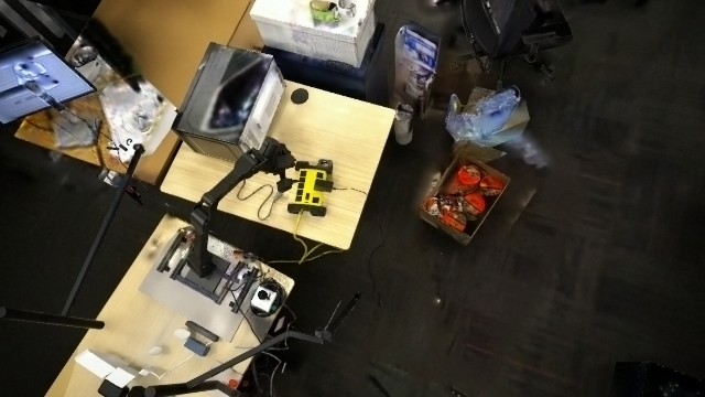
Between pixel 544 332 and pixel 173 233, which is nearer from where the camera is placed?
pixel 173 233

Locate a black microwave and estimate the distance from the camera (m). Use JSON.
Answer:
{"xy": [238, 79], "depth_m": 1.924}

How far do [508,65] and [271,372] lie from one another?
243.9cm

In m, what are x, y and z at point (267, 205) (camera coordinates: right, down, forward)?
(-0.370, 0.031, 2.009)

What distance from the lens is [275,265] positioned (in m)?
2.795

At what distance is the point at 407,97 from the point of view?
2.955m

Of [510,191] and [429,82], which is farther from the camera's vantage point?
[510,191]

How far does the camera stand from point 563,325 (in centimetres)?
252.1

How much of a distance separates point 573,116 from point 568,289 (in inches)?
43.29

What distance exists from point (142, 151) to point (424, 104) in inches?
65.18

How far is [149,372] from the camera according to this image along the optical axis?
1.741m

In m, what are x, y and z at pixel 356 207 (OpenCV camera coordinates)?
(0.016, 0.040, 1.967)

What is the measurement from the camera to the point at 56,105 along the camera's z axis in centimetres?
222.4

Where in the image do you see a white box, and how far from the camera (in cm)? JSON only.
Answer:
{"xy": [302, 41], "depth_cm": 222.7}

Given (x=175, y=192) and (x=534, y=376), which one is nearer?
(x=175, y=192)

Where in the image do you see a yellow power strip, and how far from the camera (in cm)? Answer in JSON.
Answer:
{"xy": [316, 200], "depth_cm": 195.0}

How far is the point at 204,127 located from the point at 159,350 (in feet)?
2.934

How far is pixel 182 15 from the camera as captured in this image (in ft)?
8.336

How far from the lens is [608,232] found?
8.747ft

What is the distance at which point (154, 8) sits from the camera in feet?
8.458
